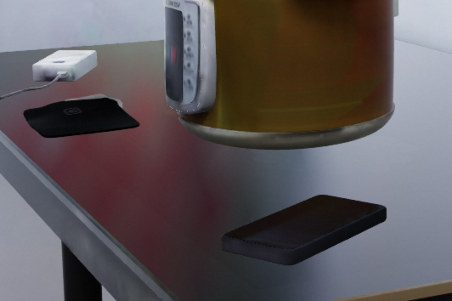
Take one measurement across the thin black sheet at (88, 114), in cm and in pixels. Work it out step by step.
Physical size ≈ 13.0 cm
Edges: (27, 122), (123, 110)
Size in the image = sqrt((123 - 27)^2 + (122 - 110)^2) = 97 px
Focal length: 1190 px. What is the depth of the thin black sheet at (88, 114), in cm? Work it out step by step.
Depth = focal length * physical size / size in the image = 1190 * 13.0 / 97 = 159.5 cm
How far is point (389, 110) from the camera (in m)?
1.473
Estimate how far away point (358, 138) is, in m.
1.435
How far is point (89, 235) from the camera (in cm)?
118.6
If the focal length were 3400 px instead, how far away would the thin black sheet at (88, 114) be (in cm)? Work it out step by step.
Depth = focal length * physical size / size in the image = 3400 * 13.0 / 97 = 455.7 cm
